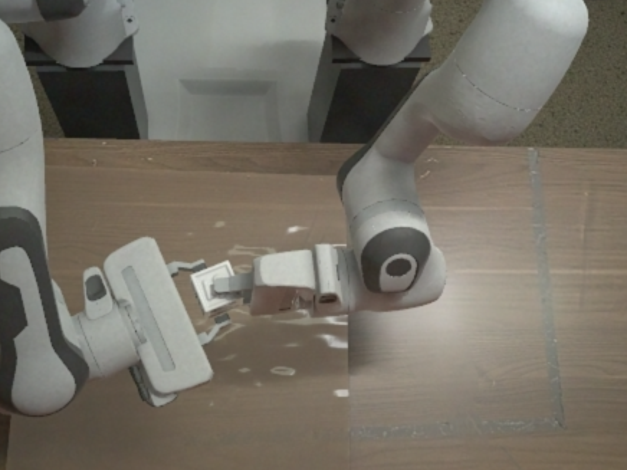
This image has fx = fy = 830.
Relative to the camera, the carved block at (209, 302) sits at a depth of one hundred four centimetres.
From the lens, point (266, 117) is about one hundred ninety-four centimetres away.
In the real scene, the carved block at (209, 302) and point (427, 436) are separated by forty-three centimetres, point to point.
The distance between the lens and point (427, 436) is one hundred twenty-five centimetres.
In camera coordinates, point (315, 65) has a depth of one hundred ninety-five centimetres.
